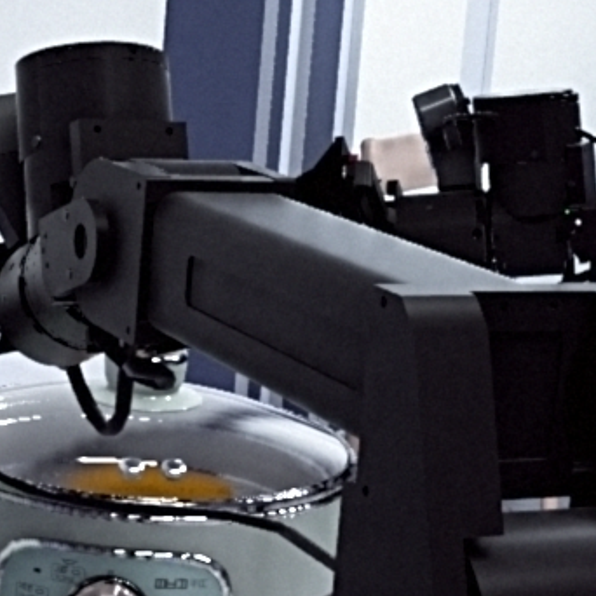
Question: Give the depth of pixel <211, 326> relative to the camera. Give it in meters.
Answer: Maybe 0.684m.

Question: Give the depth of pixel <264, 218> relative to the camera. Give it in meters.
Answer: Roughly 0.684m from the viewpoint.

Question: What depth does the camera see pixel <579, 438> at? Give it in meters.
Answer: It's 0.593m away.

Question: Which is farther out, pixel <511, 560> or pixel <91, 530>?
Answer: My answer is pixel <91, 530>.

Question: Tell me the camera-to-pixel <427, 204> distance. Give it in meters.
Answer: 1.316m.

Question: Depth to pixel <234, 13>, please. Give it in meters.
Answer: I'd say 2.647m.

